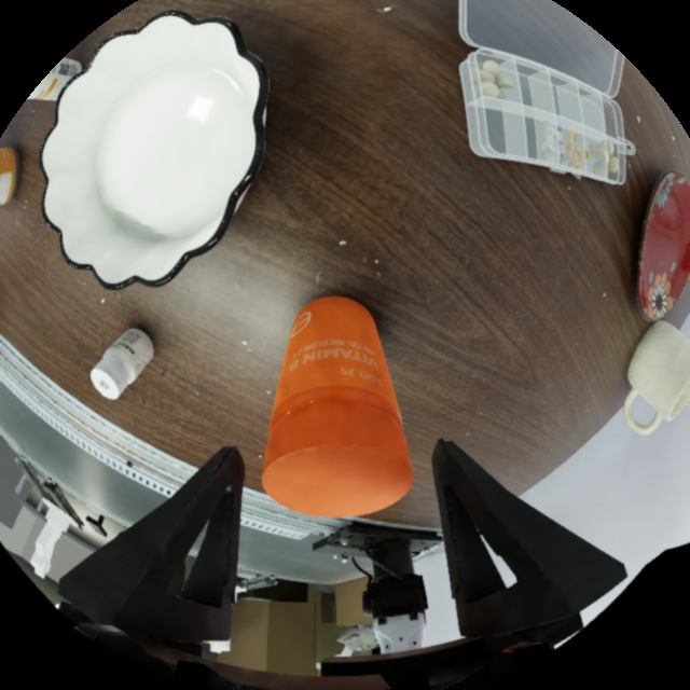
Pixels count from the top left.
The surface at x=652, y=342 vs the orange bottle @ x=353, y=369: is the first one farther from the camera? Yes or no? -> Yes
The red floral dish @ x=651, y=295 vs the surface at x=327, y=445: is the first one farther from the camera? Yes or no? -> Yes
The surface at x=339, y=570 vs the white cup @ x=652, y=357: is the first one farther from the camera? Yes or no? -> Yes
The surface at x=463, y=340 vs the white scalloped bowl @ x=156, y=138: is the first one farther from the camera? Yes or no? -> Yes
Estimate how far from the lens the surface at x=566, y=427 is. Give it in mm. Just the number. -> 259
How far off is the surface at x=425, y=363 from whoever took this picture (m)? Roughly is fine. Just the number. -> 0.19
